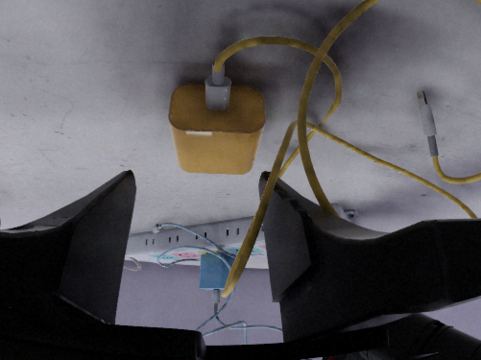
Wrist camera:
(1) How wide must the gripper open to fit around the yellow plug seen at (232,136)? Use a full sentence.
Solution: A gripper closing on the yellow plug seen at (232,136) needs an opening of about 1.7 in.
